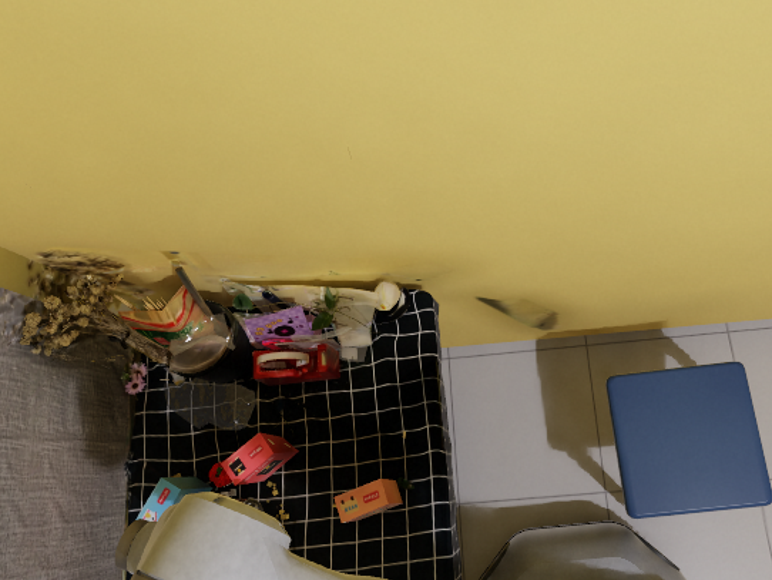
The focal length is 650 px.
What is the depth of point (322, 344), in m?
1.12
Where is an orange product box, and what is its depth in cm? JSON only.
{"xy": [356, 498], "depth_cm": 101.2}
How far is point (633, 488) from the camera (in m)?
1.36
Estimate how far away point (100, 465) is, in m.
1.10
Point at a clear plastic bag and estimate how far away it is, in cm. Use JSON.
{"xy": [215, 411], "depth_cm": 115.9}
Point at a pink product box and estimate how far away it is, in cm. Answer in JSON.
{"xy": [267, 448], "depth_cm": 104.9}
